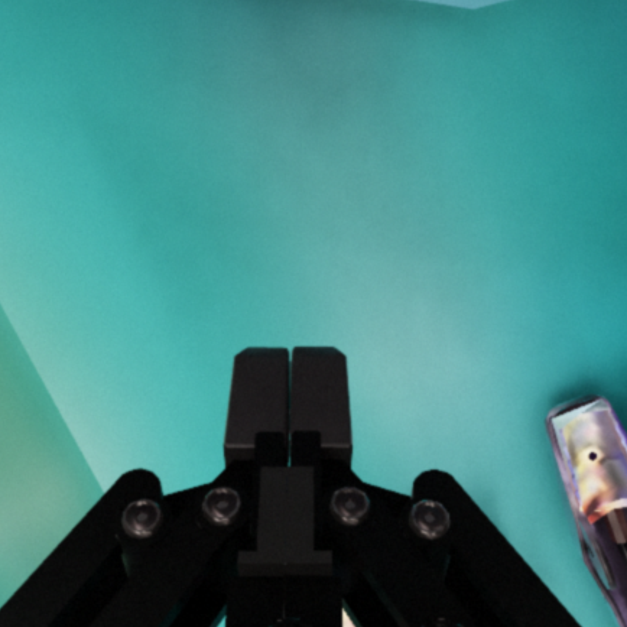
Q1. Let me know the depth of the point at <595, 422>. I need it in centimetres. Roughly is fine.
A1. 25

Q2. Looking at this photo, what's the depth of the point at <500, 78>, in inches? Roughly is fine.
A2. 9

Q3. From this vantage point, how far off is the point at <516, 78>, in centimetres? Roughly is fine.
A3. 23

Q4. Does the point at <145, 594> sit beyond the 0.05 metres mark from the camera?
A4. yes

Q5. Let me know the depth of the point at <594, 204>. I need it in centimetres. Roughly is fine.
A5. 24

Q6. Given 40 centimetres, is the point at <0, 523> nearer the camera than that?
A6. yes

